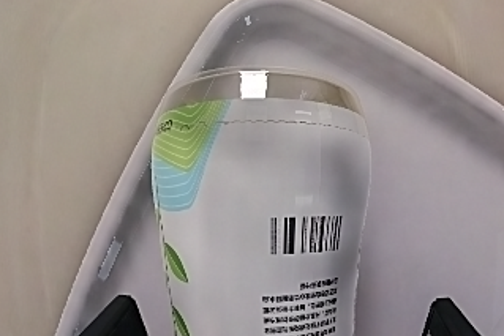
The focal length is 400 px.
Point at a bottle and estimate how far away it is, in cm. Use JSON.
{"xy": [250, 223], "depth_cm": 9.4}
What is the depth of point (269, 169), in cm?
9.3
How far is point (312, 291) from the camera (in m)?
0.100
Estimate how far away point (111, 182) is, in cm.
16.4
